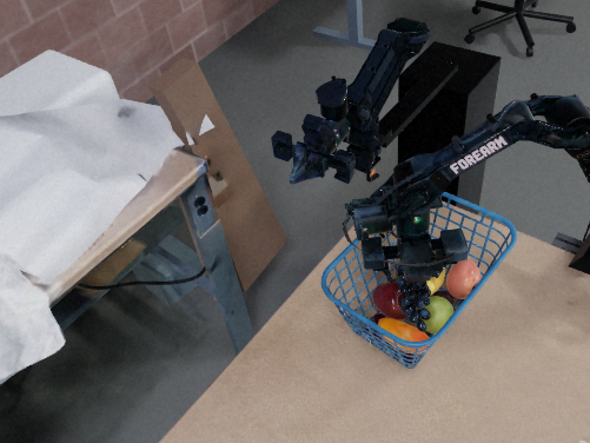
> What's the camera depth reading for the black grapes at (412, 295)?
1.112 meters.
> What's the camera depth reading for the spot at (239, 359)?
1.188 meters.
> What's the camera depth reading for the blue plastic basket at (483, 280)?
1.042 meters.
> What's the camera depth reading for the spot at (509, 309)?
1.200 meters.
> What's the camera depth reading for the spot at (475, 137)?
0.903 meters.
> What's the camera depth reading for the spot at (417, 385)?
1.109 meters.
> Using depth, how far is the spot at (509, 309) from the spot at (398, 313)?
0.232 meters.
